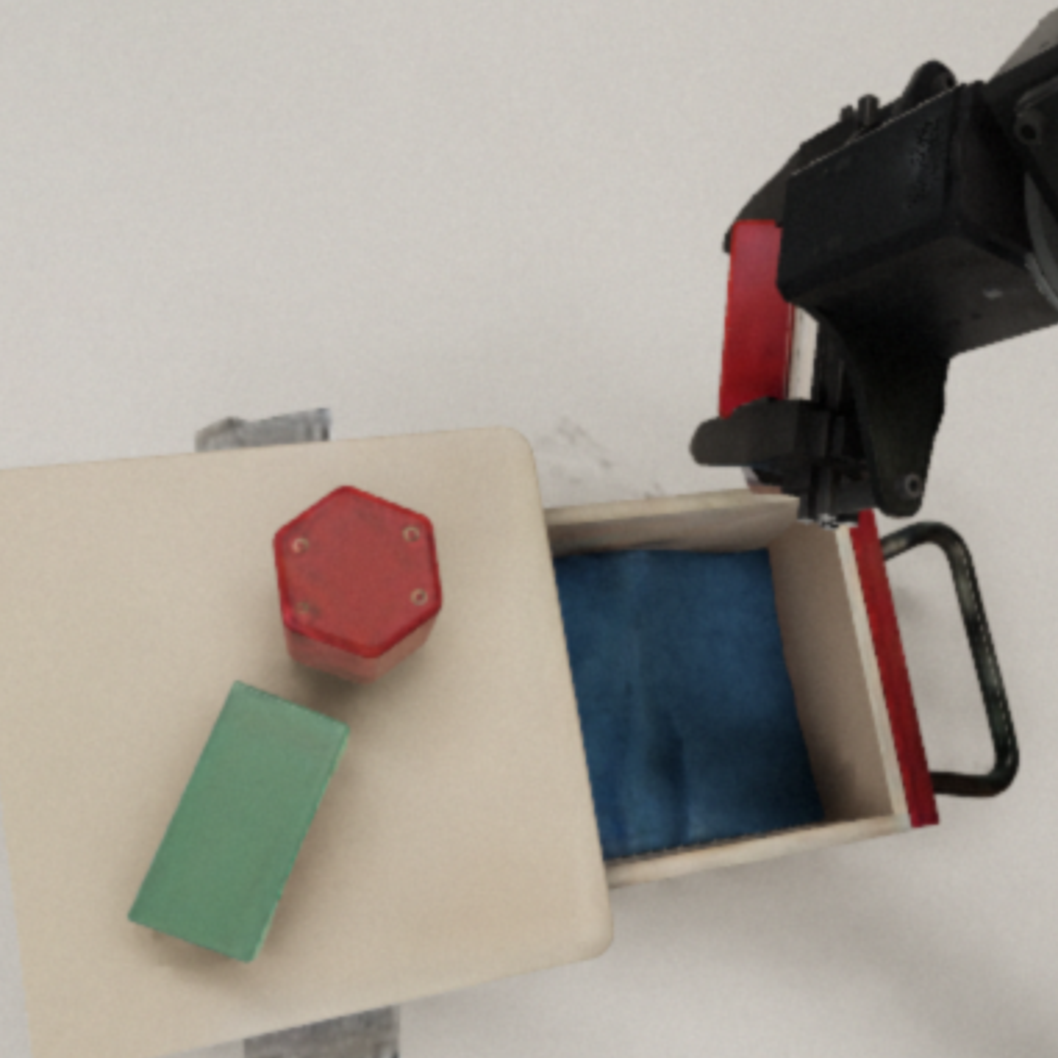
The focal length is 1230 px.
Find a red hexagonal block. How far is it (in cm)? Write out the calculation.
Location: (354, 537)
Opposite edges: (278, 593), (438, 574)
Size in pixels = sqrt((438 - 278)^2 + (593 - 574)^2) = 161 px
Actual size ≈ 3.7 cm
Distance from the camera = focal length * actual size / size in pixels = 1230 * 3.7 / 161 = 28.3 cm
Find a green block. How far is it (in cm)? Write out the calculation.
Location: (229, 853)
Opposite edges: (189, 943), (291, 701)
Size in pixels = sqrt((291 - 189)^2 + (943 - 701)^2) = 263 px
Actual size ≈ 5.9 cm
Distance from the camera = focal length * actual size / size in pixels = 1230 * 5.9 / 263 = 27.6 cm
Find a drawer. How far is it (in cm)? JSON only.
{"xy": [862, 667], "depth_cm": 38.3}
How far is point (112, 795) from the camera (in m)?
0.310
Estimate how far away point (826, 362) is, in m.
0.285
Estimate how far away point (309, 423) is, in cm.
44.8
